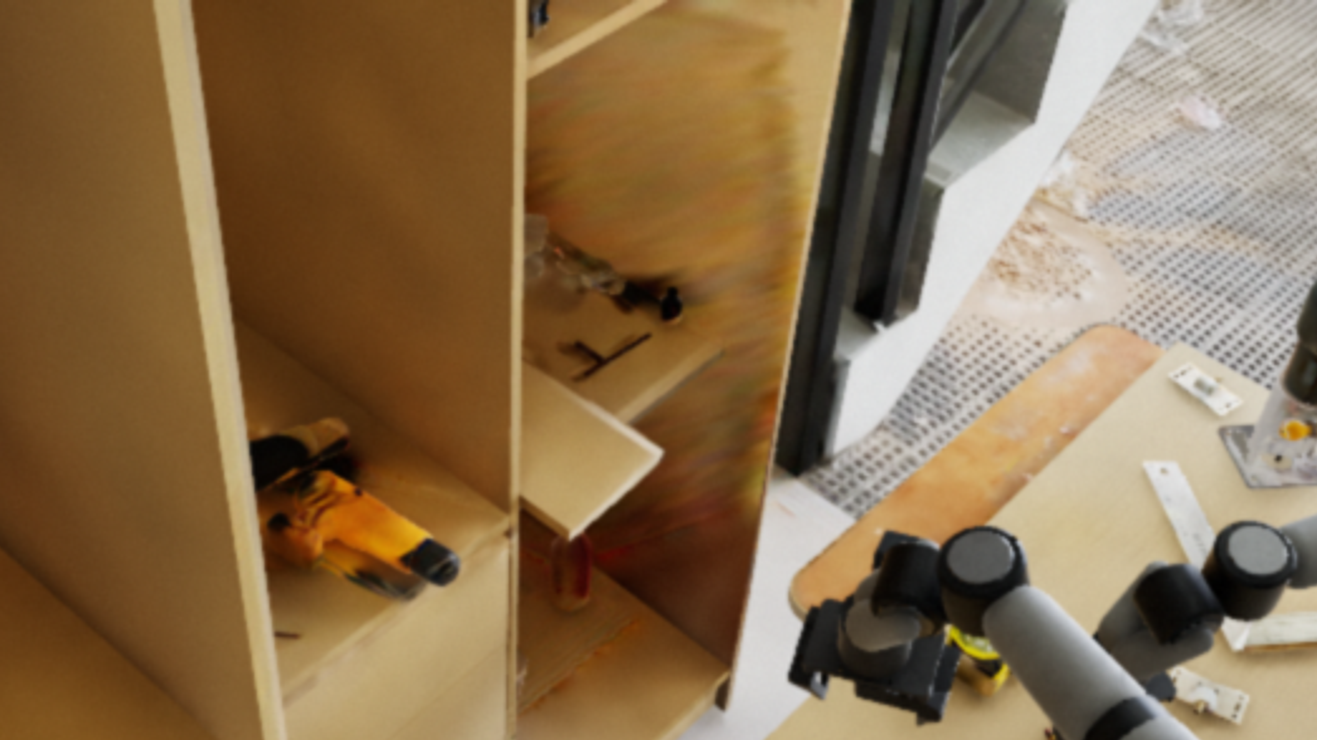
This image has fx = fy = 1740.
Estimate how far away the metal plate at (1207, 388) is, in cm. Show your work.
Real span ≈ 7.5 cm
Edges: (1182, 367), (1235, 407)
Apparent span = √((1235 - 1182)² + (407 - 367)²) = 66 px
Distance = focal length · real span / apparent span = 1740 · 7.5 / 66 = 197.7 cm
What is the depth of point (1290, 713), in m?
1.624
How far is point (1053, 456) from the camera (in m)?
1.873
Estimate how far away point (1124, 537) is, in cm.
177.0
